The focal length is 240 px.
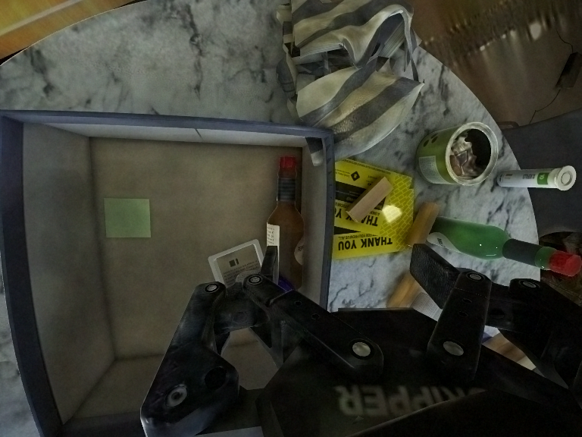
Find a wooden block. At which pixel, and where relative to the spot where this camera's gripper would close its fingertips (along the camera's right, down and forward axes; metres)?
(362, 202), offset (0.071, -0.045, 0.190)

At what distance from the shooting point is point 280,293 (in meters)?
0.101

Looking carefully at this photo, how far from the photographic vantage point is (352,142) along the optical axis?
0.861 feet

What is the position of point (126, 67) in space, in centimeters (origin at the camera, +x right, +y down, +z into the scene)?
(-19.7, -18.1, 29.2)

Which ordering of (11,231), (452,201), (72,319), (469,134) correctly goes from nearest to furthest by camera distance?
(11,231) < (72,319) < (469,134) < (452,201)

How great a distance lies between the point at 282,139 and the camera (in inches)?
11.51

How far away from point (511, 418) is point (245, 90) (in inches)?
14.22

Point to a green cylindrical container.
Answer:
(461, 142)

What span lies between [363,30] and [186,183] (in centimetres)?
27.0

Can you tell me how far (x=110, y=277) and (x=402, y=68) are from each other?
50.5cm

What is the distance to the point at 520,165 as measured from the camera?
821 mm

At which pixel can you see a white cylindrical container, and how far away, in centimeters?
(542,180), 36.3 centimeters

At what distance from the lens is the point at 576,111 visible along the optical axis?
2.323 ft

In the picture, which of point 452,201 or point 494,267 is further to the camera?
point 494,267

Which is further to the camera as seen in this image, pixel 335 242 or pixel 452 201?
pixel 452 201

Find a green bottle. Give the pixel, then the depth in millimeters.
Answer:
[474, 238], 328 millimeters

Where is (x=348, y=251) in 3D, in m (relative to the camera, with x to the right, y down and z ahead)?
(0.093, 0.053, 0.389)

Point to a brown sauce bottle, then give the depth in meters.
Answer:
[288,218], 0.311 meters

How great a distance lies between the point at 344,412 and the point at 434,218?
0.392 metres

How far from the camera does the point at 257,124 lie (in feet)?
0.726

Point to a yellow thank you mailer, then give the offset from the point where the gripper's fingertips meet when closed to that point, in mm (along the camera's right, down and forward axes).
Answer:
(356, 240), offset (70, 13, 219)

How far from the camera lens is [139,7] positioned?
0.285 m

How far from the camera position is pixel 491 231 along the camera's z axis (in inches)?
12.51
